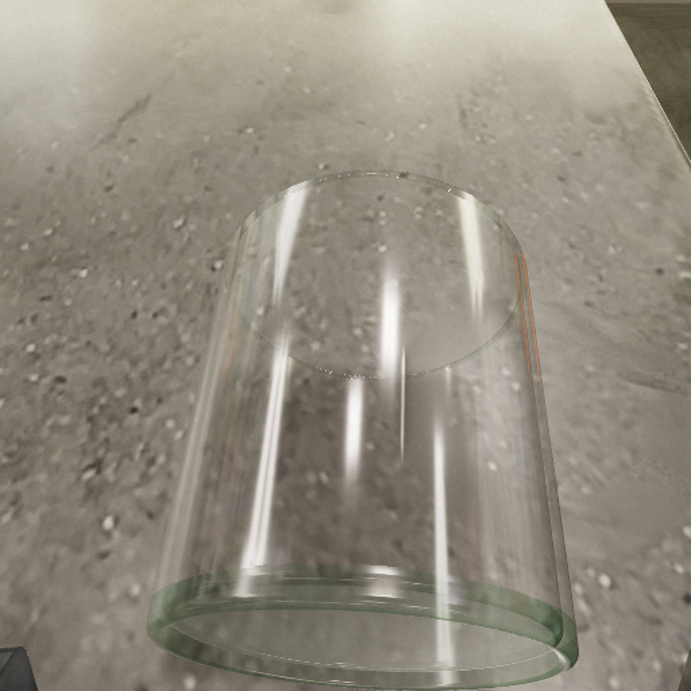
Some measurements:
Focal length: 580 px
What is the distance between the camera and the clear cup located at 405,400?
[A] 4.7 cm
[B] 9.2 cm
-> B
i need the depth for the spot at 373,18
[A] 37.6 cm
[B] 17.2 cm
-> A
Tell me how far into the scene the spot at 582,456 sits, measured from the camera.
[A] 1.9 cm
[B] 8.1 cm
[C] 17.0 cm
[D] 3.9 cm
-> C
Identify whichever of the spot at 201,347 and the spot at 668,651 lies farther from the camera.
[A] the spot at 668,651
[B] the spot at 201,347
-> B
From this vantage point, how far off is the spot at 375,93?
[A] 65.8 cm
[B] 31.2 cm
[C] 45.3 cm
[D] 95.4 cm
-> B
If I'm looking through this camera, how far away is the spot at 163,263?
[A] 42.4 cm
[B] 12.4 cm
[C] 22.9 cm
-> C
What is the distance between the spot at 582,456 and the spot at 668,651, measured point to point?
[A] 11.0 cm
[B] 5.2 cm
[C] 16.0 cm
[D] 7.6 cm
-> B
